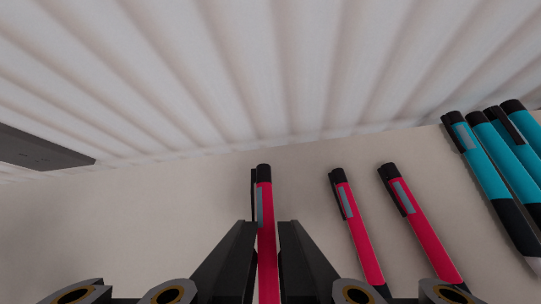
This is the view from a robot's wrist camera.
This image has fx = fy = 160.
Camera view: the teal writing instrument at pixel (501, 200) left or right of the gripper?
right

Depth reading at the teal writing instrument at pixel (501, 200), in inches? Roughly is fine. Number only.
4

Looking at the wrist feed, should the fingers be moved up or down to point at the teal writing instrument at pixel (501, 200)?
up

